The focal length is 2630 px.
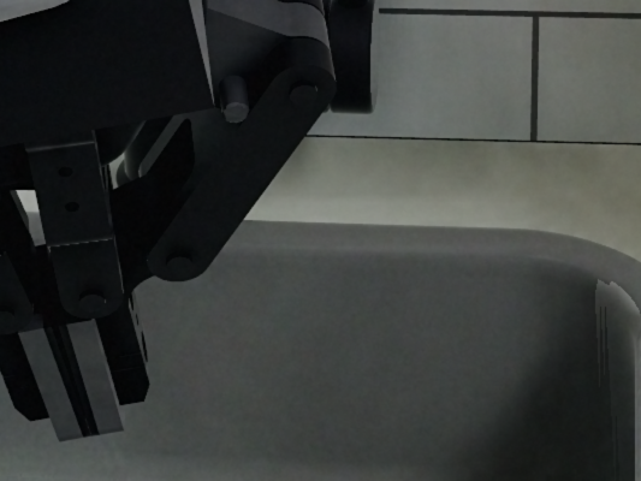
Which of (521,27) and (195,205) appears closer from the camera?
(195,205)

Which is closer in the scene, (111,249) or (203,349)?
(111,249)

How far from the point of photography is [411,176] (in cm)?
66.1

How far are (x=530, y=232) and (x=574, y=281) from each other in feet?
0.058

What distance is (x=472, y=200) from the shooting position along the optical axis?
0.650 metres

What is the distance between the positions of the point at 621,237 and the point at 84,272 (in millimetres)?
183

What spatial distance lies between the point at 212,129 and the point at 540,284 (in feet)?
0.527

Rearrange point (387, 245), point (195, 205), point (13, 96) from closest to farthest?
point (13, 96), point (195, 205), point (387, 245)

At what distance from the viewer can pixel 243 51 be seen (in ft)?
1.529

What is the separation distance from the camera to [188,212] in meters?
0.483

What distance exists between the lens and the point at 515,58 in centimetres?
66.2

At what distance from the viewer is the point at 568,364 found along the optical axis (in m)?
0.626

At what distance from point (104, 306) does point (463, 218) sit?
0.165 metres

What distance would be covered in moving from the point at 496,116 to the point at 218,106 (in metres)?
0.206

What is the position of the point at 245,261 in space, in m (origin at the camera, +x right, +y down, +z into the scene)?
(-0.018, 0.005, 0.627)

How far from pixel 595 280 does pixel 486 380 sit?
0.041 m

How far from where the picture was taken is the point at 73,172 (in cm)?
46.6

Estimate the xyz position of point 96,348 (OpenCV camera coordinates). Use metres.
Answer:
(-0.043, 0.021, 0.509)

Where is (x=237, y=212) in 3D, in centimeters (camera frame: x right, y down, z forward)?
(-1.5, -0.5, 48.5)

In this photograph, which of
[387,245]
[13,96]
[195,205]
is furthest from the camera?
[387,245]

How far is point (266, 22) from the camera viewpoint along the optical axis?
0.464m

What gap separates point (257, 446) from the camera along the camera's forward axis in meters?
0.649
